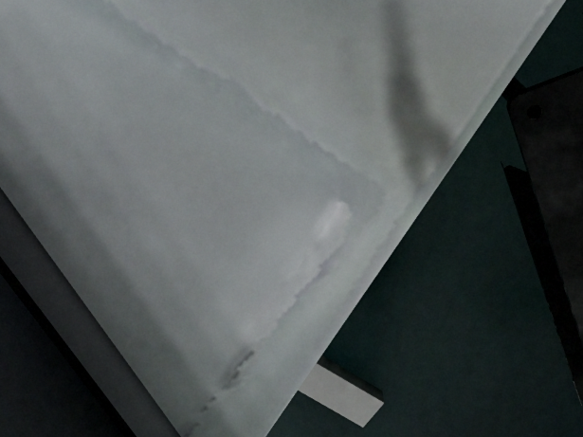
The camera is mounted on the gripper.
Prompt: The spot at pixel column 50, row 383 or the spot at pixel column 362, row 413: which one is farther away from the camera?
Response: The spot at pixel column 362, row 413 is further away.

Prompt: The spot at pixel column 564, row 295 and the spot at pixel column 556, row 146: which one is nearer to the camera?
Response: It's the spot at pixel column 556, row 146.

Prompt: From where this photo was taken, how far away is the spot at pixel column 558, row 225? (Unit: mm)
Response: I'd estimate 736 millimetres.

